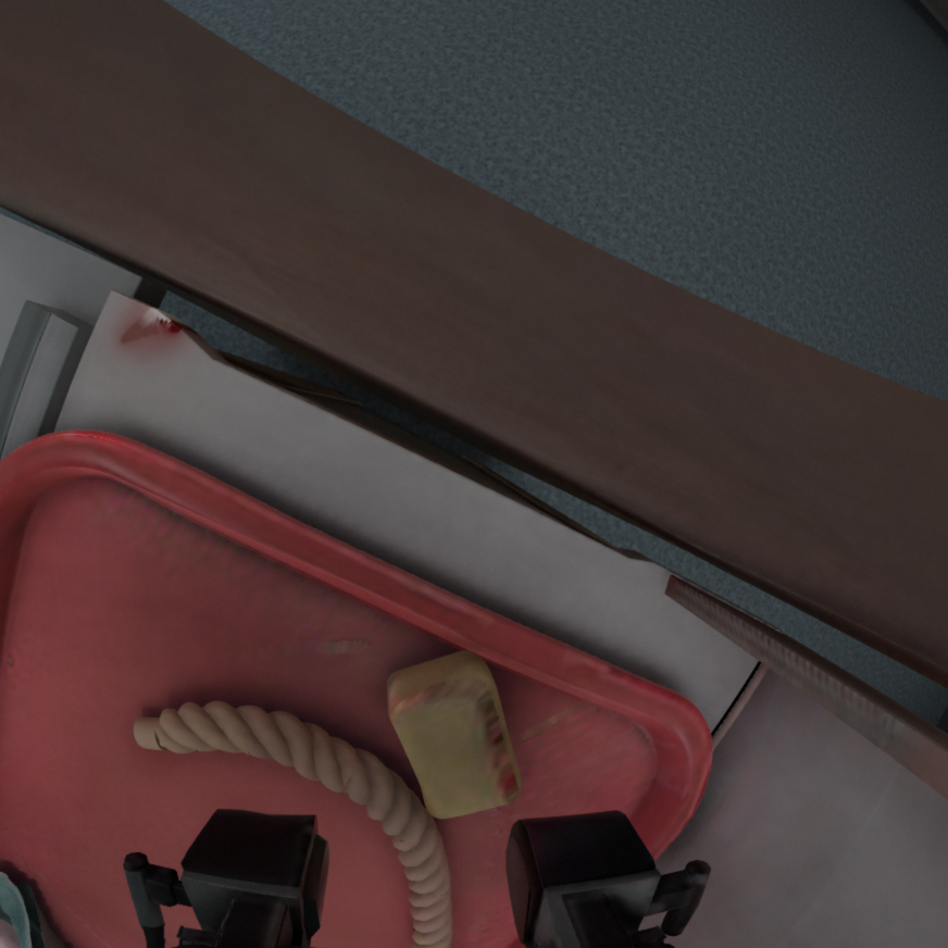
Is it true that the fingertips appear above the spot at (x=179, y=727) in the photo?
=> No.
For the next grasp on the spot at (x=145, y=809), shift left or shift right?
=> From what I can see, left.
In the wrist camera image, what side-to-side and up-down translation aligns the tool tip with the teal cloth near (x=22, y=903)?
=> Shift 21.8 cm left and 14.8 cm down.
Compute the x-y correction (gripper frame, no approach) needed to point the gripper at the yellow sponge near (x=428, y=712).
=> Shift 0.2 cm right and 2.6 cm up.
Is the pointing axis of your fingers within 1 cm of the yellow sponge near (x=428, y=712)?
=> no
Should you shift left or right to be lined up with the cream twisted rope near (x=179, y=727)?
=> The answer is left.
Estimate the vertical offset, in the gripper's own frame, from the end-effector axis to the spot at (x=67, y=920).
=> A correction of 17.3 cm down.
